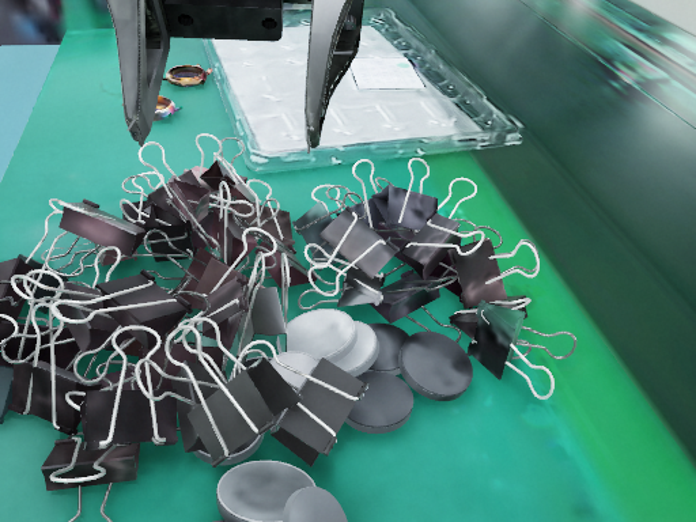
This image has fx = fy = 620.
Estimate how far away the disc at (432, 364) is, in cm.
33.8
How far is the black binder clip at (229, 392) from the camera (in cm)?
27.3
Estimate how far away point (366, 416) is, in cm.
32.2
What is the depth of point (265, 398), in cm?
28.9
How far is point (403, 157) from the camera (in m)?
0.553
